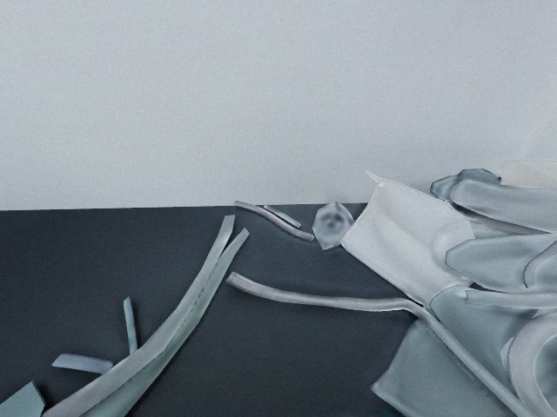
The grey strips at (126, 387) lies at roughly 151 millimetres from the camera.
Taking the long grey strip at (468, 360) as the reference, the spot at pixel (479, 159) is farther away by 466 millimetres.
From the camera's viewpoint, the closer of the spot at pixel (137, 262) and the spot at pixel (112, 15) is the spot at pixel (137, 262).
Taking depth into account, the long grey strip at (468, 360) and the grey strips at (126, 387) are 174 millimetres apart.
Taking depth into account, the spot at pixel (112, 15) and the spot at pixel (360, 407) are 400 millimetres apart.
